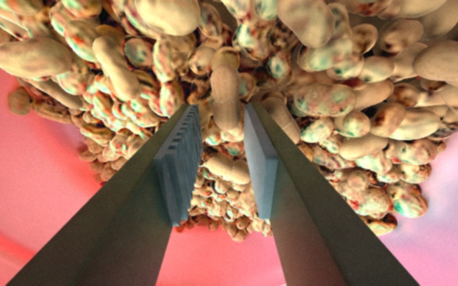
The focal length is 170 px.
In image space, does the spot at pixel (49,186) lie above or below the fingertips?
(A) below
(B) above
A
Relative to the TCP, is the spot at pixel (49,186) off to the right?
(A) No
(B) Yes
A
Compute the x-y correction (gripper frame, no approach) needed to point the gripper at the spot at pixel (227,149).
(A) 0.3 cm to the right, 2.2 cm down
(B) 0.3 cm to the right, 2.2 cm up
A
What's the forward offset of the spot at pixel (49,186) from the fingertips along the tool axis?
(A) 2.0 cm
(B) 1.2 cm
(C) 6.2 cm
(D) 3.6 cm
C
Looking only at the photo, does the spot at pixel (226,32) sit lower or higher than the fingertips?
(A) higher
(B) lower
A
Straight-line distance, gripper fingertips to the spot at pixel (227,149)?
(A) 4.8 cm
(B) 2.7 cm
B
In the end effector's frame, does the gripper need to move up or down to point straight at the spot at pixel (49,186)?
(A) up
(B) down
B
